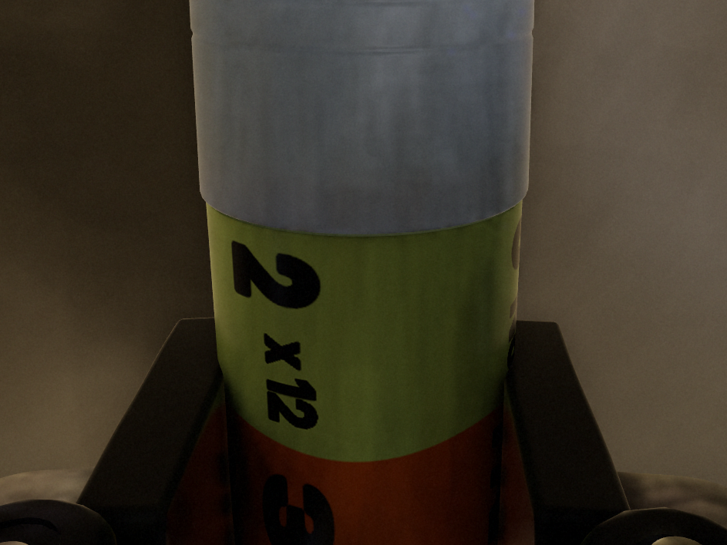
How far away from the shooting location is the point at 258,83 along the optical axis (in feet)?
0.228

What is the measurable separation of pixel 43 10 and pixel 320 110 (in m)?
0.075

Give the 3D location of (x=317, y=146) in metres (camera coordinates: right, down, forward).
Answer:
(-0.003, -0.009, 0.069)

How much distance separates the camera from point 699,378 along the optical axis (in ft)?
0.463

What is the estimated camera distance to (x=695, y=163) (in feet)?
0.424

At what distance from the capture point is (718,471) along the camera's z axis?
14.7 cm

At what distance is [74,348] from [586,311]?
7.9 centimetres

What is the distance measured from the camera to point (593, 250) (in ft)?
0.442

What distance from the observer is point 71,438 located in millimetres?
151

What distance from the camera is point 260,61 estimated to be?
0.069 meters

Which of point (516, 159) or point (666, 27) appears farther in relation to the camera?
point (666, 27)

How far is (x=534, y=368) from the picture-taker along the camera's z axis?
8.5 cm

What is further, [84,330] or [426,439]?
[84,330]

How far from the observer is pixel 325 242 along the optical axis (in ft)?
0.236

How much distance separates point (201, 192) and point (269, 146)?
0.040 feet

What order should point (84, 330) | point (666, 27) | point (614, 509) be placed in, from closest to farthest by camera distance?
1. point (614, 509)
2. point (666, 27)
3. point (84, 330)

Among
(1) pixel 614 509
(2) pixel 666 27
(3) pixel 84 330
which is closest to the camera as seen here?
(1) pixel 614 509

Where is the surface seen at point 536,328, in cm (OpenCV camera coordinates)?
(1.8, 0.6, 9.4)

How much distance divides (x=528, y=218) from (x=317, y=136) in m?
0.070

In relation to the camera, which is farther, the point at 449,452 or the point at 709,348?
the point at 709,348

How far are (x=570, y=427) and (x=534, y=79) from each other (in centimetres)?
6.4

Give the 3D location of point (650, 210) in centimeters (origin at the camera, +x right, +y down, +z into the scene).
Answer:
(4.1, -0.9, 13.2)
